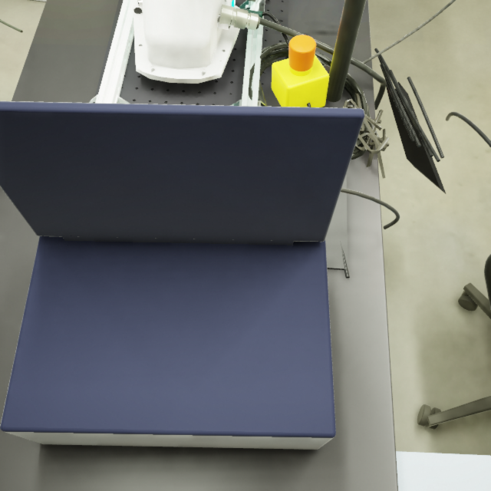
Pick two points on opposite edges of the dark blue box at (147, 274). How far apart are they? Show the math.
True size ≈ 33.1 cm
Edges: (32, 272), (327, 278)
Size in the image = √((327 − 32)² + (278 − 272)²) = 295 px
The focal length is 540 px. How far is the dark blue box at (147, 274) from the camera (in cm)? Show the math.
Distance = focal length × true size ÷ size in the image = 540 × 33.1 ÷ 295 = 60.6 cm
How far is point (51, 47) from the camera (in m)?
0.933
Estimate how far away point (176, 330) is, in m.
0.574
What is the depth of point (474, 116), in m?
2.018
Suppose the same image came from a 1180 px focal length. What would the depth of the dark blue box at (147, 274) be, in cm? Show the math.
Distance = focal length × true size ÷ size in the image = 1180 × 33.1 ÷ 295 = 132.4 cm
